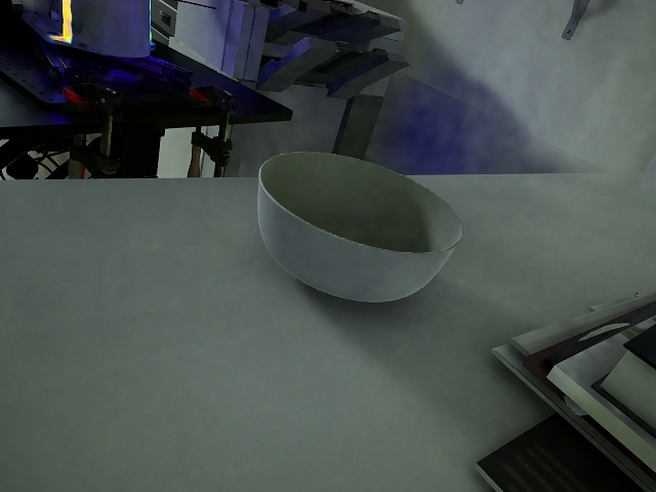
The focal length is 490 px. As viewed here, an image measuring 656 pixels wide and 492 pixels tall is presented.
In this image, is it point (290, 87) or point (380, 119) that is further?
point (380, 119)

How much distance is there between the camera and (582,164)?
4.472 ft

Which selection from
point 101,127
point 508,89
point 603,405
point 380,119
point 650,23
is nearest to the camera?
point 603,405

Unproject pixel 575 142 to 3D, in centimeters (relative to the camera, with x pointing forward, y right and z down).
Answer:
(137.2, 69.2, -28.8)

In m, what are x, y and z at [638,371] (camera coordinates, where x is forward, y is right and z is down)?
(0.286, 0.181, 0.073)

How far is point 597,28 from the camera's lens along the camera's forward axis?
130.1 centimetres

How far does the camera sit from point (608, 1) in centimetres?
127.3

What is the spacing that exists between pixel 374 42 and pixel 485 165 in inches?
20.76

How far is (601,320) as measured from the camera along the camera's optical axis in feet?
1.392

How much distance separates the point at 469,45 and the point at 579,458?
1.556 m

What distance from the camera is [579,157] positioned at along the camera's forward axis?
136.8 centimetres

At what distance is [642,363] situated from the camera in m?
0.284

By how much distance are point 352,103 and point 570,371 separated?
1.386 m

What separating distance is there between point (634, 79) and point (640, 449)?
125.6 cm

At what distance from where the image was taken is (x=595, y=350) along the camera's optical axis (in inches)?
13.44

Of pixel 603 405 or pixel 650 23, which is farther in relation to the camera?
pixel 650 23

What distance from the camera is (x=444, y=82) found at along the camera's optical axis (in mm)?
1697
